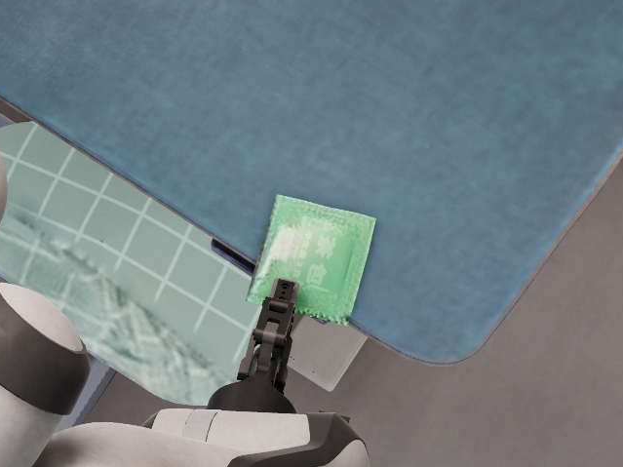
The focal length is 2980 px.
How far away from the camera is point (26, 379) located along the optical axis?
71.74 inches

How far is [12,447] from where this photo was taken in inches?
72.34

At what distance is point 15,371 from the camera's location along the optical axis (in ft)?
5.970

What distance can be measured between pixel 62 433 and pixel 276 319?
1.541ft

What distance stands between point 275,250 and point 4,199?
0.399 metres

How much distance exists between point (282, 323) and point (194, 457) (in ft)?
1.264

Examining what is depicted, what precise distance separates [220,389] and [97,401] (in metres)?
0.762

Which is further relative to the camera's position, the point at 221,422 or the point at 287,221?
the point at 287,221

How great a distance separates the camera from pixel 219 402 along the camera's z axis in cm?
236.8

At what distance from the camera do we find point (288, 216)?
250.3 cm

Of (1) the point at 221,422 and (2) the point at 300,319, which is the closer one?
(1) the point at 221,422

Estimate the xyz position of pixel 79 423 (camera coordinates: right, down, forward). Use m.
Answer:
(-0.239, 0.196, 3.062)

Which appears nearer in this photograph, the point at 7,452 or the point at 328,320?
the point at 7,452

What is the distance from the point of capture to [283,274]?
97.87 inches

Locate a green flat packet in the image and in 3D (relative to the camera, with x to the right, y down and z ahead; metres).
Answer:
[335, 236], at (0.020, 0.002, 2.496)

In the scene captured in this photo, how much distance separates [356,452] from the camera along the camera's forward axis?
2197mm

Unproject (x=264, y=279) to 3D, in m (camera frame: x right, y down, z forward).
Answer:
(-0.039, 0.038, 2.488)

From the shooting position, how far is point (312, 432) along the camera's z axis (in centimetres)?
218.2
